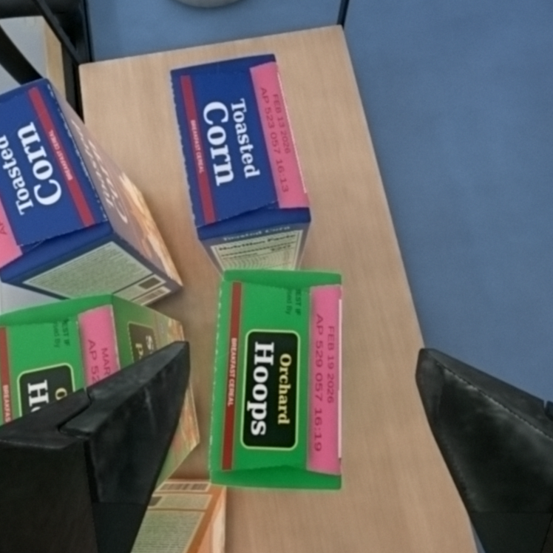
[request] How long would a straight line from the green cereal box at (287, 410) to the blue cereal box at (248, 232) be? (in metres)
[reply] Approximately 0.065 metres.
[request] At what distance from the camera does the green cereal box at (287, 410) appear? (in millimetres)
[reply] About 138 millimetres.
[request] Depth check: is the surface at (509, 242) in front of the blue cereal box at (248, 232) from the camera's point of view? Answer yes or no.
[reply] no
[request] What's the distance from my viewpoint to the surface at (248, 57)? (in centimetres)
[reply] It's about 16.8 centimetres away.
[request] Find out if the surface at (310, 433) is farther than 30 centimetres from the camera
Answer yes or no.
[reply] no
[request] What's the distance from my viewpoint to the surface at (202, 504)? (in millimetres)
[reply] Roughly 201 millimetres.
